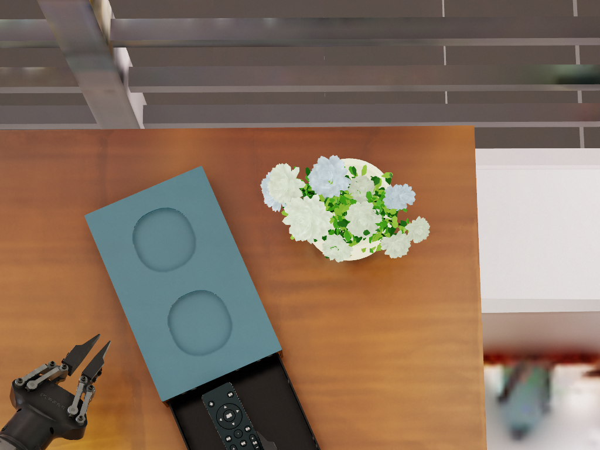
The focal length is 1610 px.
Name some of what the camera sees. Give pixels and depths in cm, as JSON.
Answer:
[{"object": "white pot", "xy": [334, 193], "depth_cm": 179.1}, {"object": "black remote control", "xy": [235, 432], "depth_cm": 178.3}]

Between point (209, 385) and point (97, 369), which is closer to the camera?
point (97, 369)

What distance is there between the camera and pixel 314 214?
1767 millimetres

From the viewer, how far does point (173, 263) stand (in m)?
1.855

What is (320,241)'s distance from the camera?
186.0 centimetres

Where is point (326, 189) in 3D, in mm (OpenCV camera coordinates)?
(30, -39, 1786)

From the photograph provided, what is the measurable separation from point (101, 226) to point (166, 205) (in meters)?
0.079

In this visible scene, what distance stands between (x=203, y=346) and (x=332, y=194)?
231mm

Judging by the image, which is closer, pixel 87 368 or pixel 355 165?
pixel 87 368

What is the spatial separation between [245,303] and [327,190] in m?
0.168

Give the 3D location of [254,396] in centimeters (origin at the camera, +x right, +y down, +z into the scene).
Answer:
(-5.3, 19.9, 187.3)

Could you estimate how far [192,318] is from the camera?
1.840 metres

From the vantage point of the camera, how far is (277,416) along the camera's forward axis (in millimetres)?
1867

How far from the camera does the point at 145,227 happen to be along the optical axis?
1.865m

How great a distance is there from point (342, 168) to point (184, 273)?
0.226 metres

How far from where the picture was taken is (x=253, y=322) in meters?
1.835

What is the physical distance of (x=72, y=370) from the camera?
1.757m

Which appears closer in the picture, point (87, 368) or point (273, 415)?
point (87, 368)
